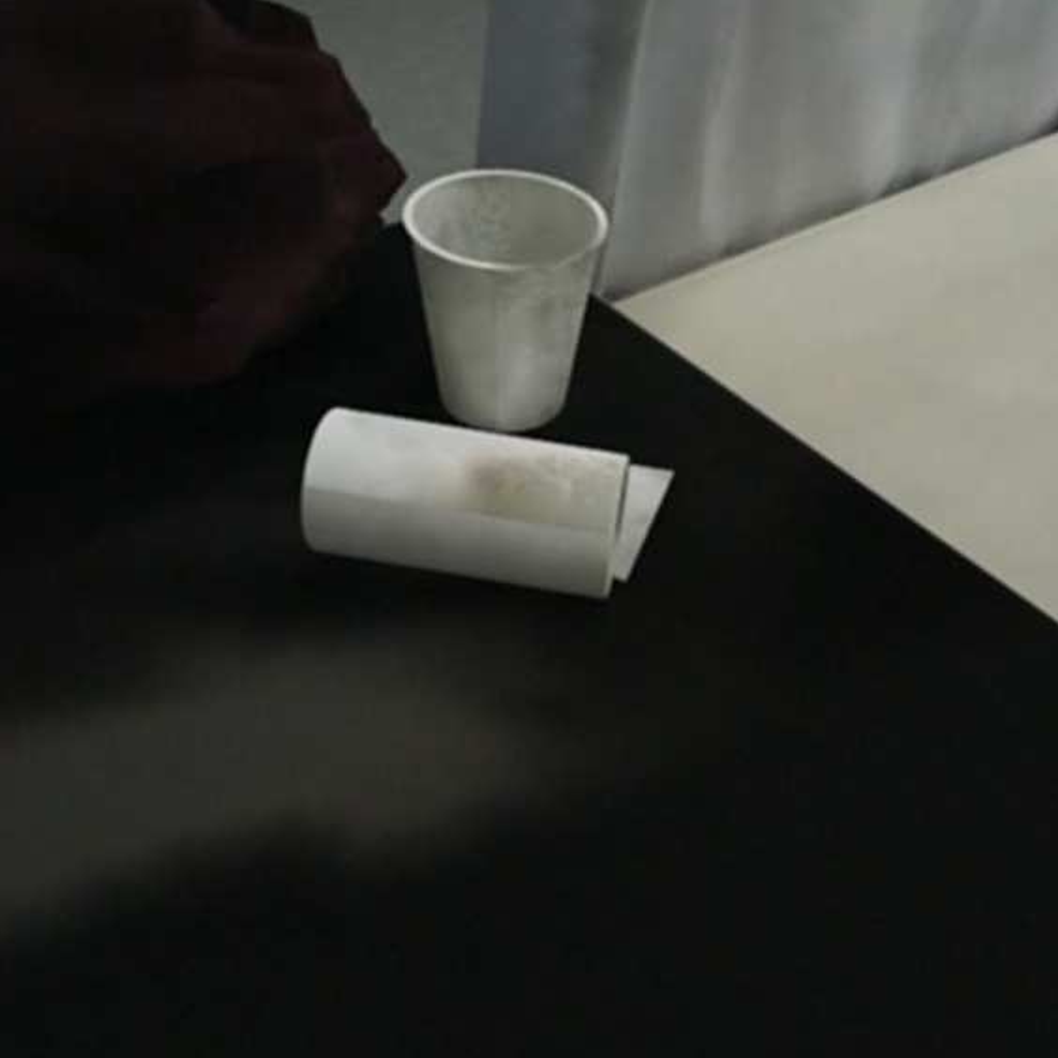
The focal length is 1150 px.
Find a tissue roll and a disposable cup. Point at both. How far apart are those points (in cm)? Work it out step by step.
Tissue roll: pixel (571, 535), depth ~ 37.3 cm
Disposable cup: pixel (494, 276), depth ~ 40.7 cm
Offset across the image ~ 9.7 cm
Depth offset = 40.7 - 37.3 = 3.4 cm
Distance = sqrt(offset across the image**2 + depth offset**2) = sqrt(9.7**2 + 3.4**2) = 10.3 cm
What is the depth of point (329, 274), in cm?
42.5
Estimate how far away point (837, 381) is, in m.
0.714
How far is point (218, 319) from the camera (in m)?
0.379
